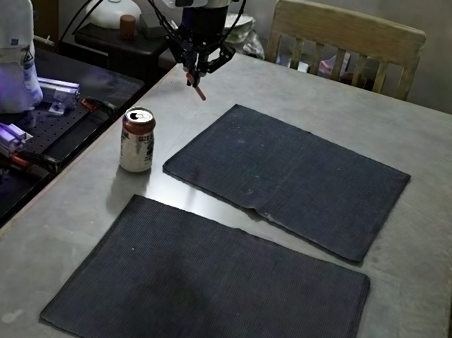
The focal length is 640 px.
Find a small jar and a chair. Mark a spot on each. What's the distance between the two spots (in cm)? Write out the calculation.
Small jar: at (130, 21), depth ≈ 239.8 cm
Chair: at (286, 21), depth ≈ 178.1 cm
Offset across the image ≈ 52.7 cm
Depth offset = 239.8 - 178.1 = 61.7 cm
Total distance = √(offset across the image² + depth offset²) = √(52.7² + 61.7²) = 81.1 cm
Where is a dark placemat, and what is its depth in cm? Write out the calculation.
Pixel: (254, 161)
Edges: (202, 131), (385, 221)
Span in the image = √((385 - 202)² + (221 - 131)²) = 204 px
Actual span ≈ 43.4 cm
Distance from the camera = focal length · actual span / span in the image = 640 · 43.4 / 204 = 136.2 cm
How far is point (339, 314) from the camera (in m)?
1.022
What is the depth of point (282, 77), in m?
1.683
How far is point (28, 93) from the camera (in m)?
1.332
